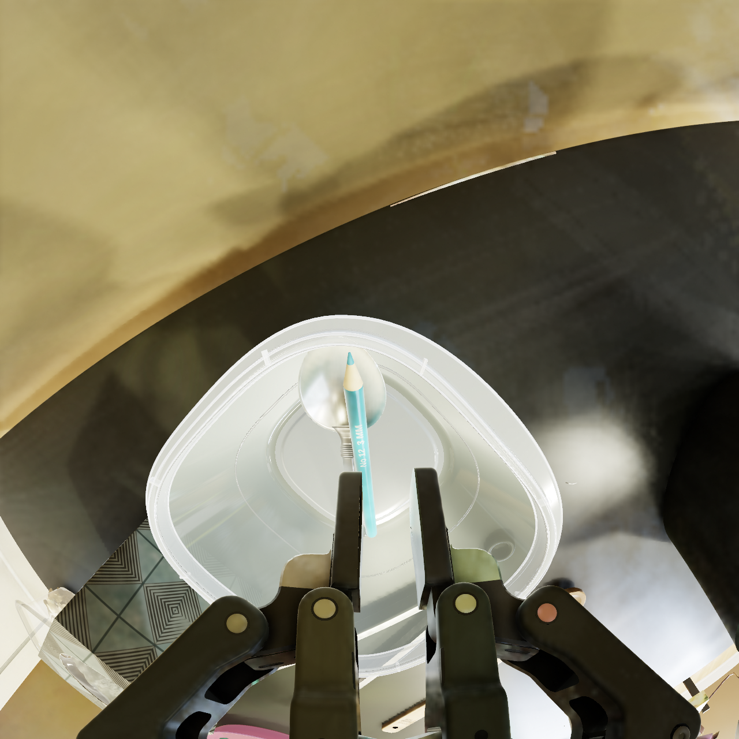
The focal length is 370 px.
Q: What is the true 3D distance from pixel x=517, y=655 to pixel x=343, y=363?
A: 11.5cm.
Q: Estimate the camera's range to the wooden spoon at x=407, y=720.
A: 27.8cm.
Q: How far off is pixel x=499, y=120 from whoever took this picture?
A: 15.2cm.
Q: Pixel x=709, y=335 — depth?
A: 19.5cm.
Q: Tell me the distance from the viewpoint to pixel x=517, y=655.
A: 6.4cm.
